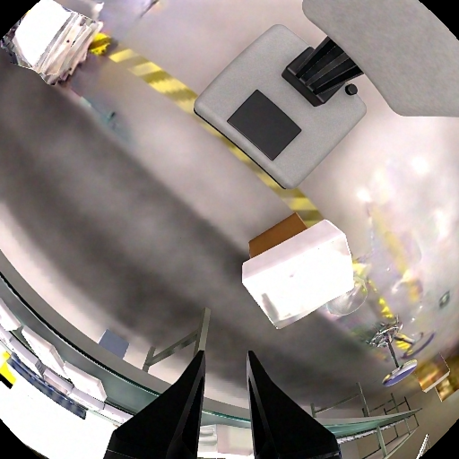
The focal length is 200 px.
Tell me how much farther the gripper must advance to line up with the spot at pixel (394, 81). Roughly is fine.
About 6 cm along the axis.

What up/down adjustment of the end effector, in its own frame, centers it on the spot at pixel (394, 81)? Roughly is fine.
In the end effector's frame, the vertical correction needed to align with the spot at pixel (394, 81) is 20 cm up.

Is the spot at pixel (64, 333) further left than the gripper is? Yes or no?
Yes

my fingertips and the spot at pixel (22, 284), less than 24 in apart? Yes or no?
Yes

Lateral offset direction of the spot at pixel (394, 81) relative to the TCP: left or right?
Right, as far as I can tell.

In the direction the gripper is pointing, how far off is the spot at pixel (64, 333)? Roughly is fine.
About 12 cm along the axis.

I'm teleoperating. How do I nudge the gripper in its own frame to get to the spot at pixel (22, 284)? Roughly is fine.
It's 41 cm left, 7 cm down and 13 cm forward in the gripper's frame.

